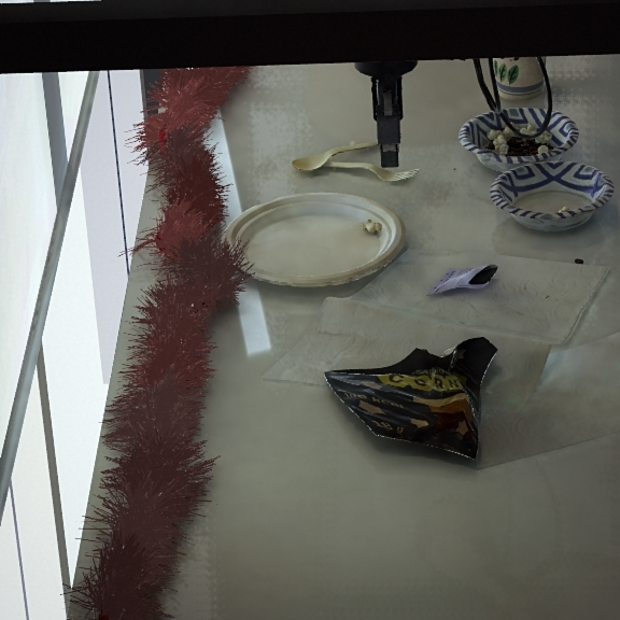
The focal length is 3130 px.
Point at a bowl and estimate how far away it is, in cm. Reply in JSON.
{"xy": [548, 187], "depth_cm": 385.9}
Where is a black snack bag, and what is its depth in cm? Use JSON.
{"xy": [431, 408], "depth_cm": 337.1}
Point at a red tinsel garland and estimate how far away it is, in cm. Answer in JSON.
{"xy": [164, 458], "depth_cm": 333.4}
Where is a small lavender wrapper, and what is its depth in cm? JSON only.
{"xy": [453, 276], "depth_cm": 367.2}
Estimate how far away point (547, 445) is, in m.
3.369
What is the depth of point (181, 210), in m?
3.745
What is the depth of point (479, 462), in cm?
334.5
